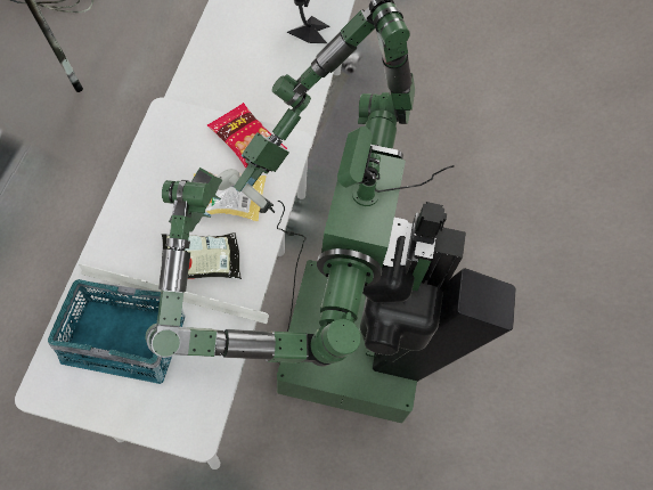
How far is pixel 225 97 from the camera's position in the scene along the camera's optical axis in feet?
7.59

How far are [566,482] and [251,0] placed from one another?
227.3cm

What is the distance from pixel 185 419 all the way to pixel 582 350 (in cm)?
178.4

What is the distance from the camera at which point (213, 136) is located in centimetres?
218.7

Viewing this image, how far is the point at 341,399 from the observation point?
7.739 ft

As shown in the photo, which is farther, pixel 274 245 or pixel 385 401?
pixel 385 401

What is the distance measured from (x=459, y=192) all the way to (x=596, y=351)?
94.1 centimetres

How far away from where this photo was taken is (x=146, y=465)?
239.4 cm

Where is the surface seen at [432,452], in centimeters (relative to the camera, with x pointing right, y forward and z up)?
(41.4, 248.2, -81.3)

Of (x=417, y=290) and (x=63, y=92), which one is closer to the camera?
(x=417, y=290)

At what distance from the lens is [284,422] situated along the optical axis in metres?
2.50

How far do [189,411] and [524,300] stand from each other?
166.7cm

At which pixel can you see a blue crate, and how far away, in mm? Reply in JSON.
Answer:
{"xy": [106, 331], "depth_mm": 1831}

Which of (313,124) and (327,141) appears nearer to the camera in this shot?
(313,124)

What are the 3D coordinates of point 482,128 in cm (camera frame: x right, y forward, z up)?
(80.0, 326.3, 59.9)

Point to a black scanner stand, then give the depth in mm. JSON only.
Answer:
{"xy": [310, 30], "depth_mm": 2474}

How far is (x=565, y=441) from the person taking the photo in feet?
8.32

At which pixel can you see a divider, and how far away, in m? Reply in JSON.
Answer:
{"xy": [189, 297], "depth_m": 1.887}

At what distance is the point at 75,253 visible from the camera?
279.1 cm

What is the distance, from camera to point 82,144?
3.07 m
